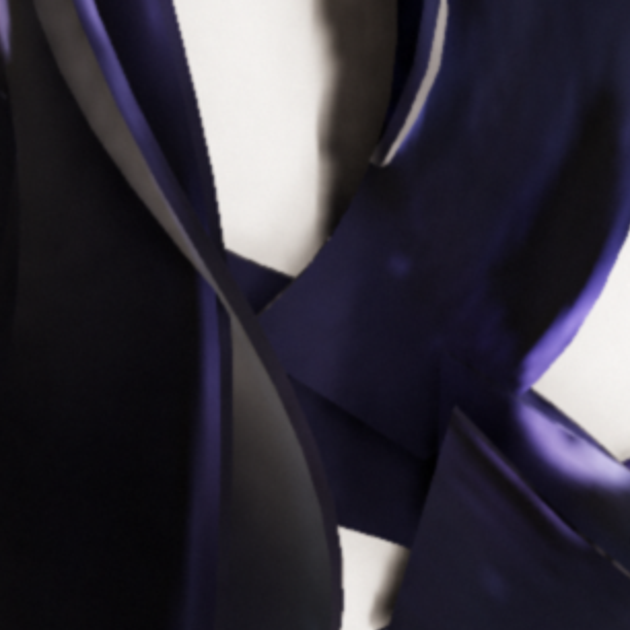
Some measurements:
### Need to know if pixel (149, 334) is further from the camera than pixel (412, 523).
no

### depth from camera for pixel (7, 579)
8.7 centimeters

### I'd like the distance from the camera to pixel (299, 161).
11.2 centimeters

